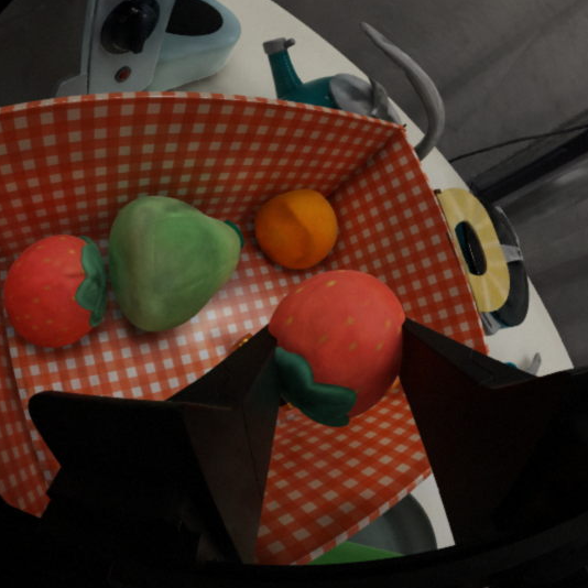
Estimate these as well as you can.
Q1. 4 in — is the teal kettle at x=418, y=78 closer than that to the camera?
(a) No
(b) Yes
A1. a

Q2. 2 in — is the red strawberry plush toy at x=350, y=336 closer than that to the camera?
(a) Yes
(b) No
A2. b

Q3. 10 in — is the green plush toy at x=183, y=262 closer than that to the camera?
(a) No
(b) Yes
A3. b

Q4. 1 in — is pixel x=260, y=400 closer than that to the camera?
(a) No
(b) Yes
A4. a

